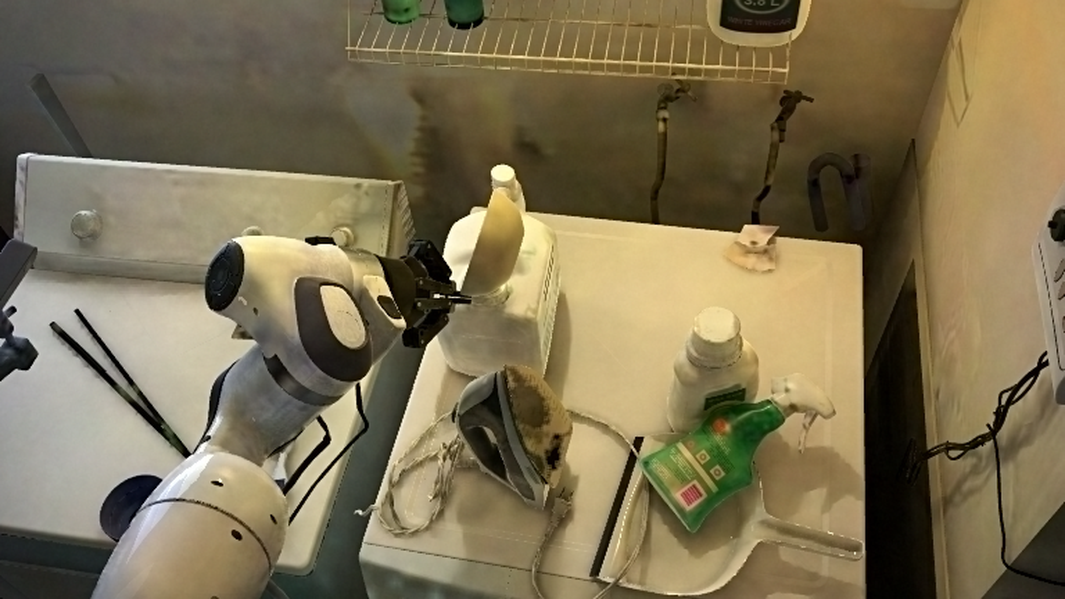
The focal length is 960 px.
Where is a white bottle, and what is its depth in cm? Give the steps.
Location: (703, 397)
Edge pixels: (670, 390), (759, 382)
Span in pixels = sqrt((759 - 670)**2 + (390 - 382)**2) = 89 px
Physical span ~ 12.4 cm
Depth = focal length * physical span / span in pixels = 960 * 12.4 / 89 = 133.8 cm
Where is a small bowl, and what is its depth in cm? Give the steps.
Location: (492, 235)
Edge pixels: (481, 295), (513, 201)
Span in pixels = sqrt((513 - 481)**2 + (295 - 201)**2) = 99 px
Physical span ~ 12.0 cm
Depth = focal length * physical span / span in pixels = 960 * 12.0 / 99 = 116.4 cm
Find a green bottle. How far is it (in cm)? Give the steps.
Location: (739, 433)
Edge pixels: (663, 499), (775, 406)
Span in pixels = sqrt((775 - 663)**2 + (499 - 406)**2) = 146 px
Physical span ~ 19.7 cm
Depth = focal length * physical span / span in pixels = 960 * 19.7 / 146 = 129.5 cm
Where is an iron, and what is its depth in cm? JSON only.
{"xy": [522, 430], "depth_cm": 121.2}
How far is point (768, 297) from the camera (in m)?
1.557
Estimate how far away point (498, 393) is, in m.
1.203
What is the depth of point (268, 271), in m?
0.903
